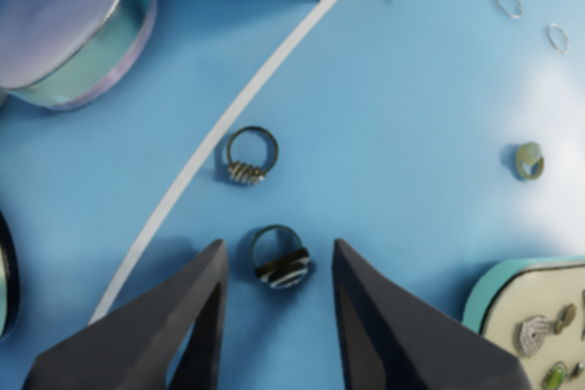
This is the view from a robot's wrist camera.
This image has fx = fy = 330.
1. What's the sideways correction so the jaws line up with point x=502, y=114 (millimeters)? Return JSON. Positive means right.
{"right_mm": 104}
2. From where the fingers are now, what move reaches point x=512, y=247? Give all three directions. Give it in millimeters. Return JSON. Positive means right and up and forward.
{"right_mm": 105, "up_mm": -11, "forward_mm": 6}
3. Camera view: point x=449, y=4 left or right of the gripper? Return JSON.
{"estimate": "right"}
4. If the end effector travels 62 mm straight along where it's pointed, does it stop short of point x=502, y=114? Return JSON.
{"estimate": false}
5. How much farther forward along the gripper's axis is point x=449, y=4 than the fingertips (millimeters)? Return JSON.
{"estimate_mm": 73}
